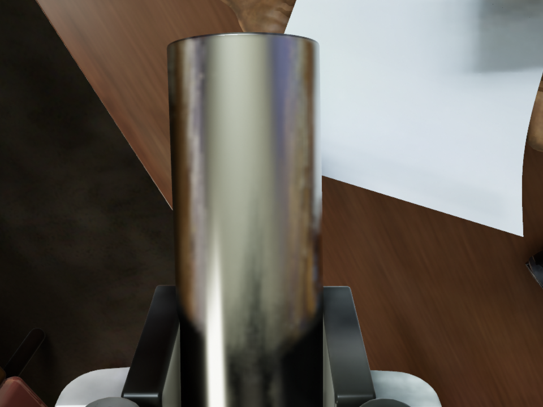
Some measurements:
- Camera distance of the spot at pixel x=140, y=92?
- 0.25 m
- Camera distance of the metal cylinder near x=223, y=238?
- 0.11 m
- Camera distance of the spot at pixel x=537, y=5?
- 0.18 m
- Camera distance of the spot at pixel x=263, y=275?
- 0.11 m
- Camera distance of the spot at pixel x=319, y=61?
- 0.12 m
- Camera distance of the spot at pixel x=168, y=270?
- 0.83 m
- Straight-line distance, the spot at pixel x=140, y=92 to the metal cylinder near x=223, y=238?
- 0.16 m
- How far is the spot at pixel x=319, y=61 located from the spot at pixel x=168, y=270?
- 0.73 m
